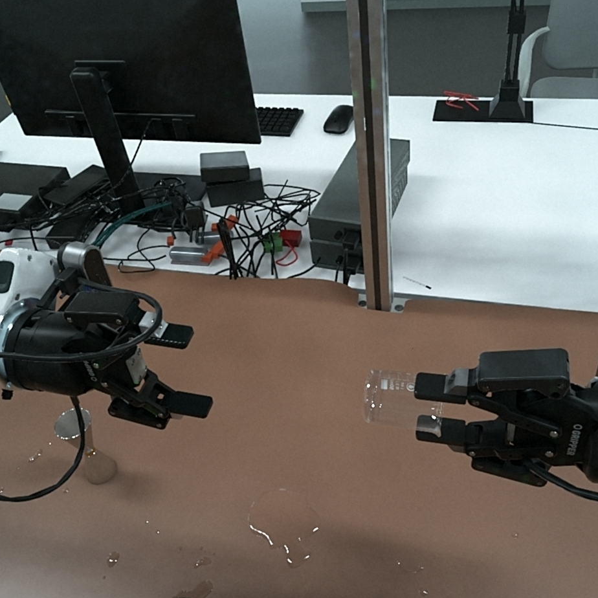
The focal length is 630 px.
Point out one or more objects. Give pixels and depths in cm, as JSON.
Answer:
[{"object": "mouse", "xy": [341, 121], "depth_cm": 151.0}, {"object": "keyboard", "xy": [283, 120], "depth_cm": 156.7}, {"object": "small clear glass", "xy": [394, 406], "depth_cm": 47.7}]

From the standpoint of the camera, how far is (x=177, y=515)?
0.836 m

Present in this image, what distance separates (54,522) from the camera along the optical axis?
850 millimetres

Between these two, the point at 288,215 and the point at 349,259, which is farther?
the point at 288,215

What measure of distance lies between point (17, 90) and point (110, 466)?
84.0 centimetres

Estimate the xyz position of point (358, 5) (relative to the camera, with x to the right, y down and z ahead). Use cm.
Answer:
(6.8, -33.5, 71.4)

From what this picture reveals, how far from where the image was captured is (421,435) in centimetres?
50.4

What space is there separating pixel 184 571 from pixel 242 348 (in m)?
0.365

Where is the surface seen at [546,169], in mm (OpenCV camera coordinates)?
(516, -269, 1311)

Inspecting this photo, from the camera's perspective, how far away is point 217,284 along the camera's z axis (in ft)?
3.812

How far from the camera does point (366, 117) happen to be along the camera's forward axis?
0.811 m

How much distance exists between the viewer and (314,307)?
1079 mm

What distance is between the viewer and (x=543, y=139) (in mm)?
1396

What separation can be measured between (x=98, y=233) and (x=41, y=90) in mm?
303

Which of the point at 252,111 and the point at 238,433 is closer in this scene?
the point at 238,433

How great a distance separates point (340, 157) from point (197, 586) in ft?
3.205

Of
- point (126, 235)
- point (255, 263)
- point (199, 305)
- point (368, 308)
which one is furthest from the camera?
point (126, 235)

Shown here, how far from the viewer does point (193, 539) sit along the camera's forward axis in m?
0.809
